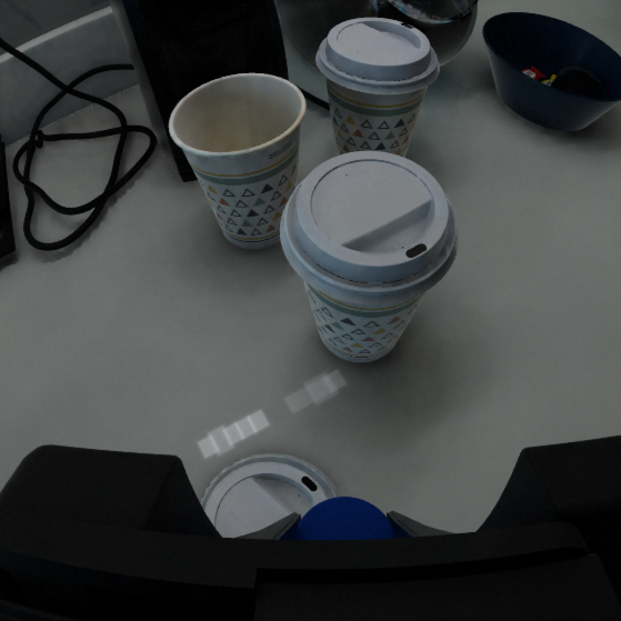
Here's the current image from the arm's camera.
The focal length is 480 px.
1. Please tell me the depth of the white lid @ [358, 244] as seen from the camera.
It's roughly 0.220 metres from the lens.
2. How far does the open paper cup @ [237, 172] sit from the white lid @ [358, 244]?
Around 0.107 metres, point to point.
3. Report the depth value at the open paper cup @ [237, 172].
Its depth is about 0.284 metres.
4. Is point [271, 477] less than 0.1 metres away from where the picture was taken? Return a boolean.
False
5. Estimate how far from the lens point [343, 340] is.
About 0.287 metres.
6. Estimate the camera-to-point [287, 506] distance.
Close to 0.265 metres.
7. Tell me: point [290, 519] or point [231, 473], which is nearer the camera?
point [290, 519]
